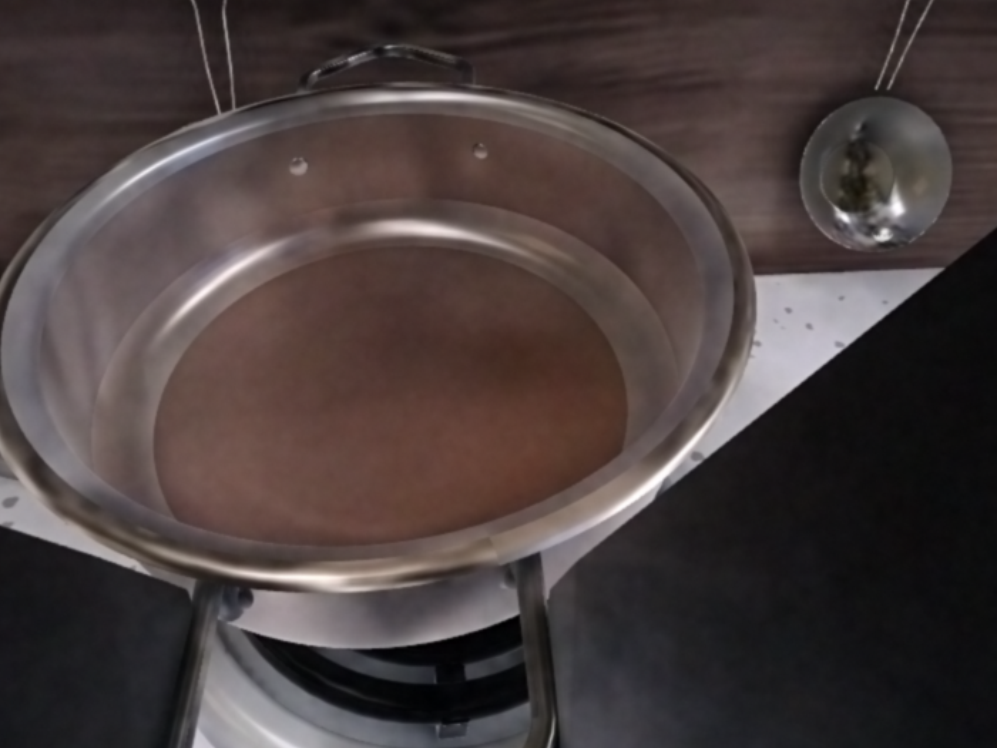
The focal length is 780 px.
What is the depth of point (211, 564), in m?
0.072
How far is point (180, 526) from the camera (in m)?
0.076
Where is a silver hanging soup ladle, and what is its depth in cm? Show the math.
Location: (853, 170)
Edges: (875, 96), (875, 252)
Span in pixels = 252 - 96 = 156 px
Physical span ~ 4.9 cm
Distance from the camera = focal length * physical span / span in pixels = 780 * 4.9 / 156 = 24.5 cm
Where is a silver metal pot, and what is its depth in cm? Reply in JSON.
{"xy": [540, 326], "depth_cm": 13.6}
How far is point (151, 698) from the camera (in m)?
0.063
